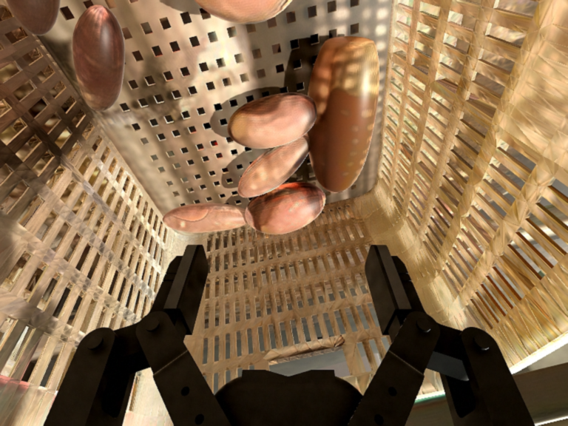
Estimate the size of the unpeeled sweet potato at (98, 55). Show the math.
Physical span ~ 8.7 cm
Opposite edges: (98, 4), (98, 110)
Span in the image = 110 - 4 = 106 px
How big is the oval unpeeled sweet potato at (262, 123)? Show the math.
Physical span ~ 9.9 cm
Opposite edges: (227, 132), (316, 110)
Span in the image = sqrt((316 - 227)**2 + (132 - 110)**2) = 92 px
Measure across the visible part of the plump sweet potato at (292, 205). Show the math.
Physical span ~ 11.2 cm
Opposite edges: (250, 224), (323, 192)
Span in the image = sqrt((323 - 250)**2 + (224 - 192)**2) = 80 px
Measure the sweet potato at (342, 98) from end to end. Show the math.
Physical span ~ 16.9 cm
Opposite edges: (335, 192), (348, 36)
Span in the image = sqrt((348 - 335)**2 + (192 - 36)**2) = 157 px
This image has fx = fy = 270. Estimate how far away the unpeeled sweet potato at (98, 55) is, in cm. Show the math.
Distance = focal length * physical span / span in the image = 270 * 8.7 / 106 = 22.2 cm
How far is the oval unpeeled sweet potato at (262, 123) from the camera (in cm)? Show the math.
Distance = focal length * physical span / span in the image = 270 * 9.9 / 92 = 29.1 cm
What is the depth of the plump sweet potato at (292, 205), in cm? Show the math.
Distance = focal length * physical span / span in the image = 270 * 11.2 / 80 = 37.8 cm
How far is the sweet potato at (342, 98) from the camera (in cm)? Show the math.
Distance = focal length * physical span / span in the image = 270 * 16.9 / 157 = 29.1 cm
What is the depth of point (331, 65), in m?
0.256
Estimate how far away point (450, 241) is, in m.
0.264
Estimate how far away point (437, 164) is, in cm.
25.5
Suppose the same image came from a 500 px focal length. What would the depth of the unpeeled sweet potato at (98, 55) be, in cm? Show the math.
Distance = focal length * physical span / span in the image = 500 * 8.7 / 106 = 41.0 cm
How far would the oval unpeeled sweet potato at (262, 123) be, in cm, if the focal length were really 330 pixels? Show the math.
Distance = focal length * physical span / span in the image = 330 * 9.9 / 92 = 35.5 cm
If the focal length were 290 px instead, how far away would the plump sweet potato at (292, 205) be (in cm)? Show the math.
Distance = focal length * physical span / span in the image = 290 * 11.2 / 80 = 40.6 cm
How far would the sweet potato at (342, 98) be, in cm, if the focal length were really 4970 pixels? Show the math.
Distance = focal length * physical span / span in the image = 4970 * 16.9 / 157 = 535.0 cm
